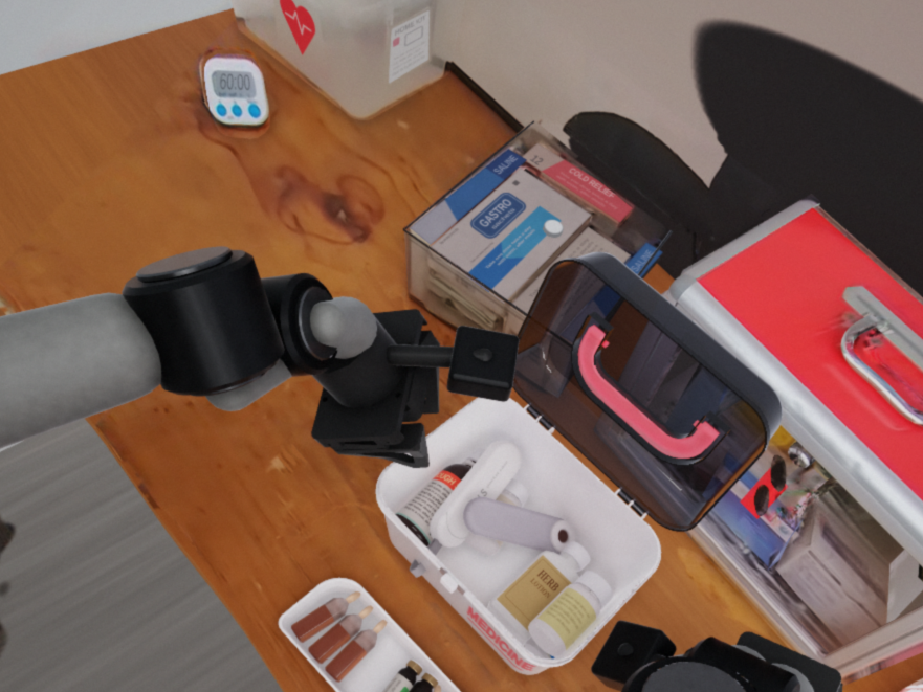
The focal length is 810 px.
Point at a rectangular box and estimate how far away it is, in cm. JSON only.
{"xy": [422, 270], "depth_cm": 84.4}
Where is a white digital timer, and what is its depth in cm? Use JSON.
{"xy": [235, 107], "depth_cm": 97.5}
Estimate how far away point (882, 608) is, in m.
0.690
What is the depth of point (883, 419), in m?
0.614
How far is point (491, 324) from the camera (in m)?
0.832
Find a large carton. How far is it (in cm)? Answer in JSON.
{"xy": [504, 252], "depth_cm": 82.0}
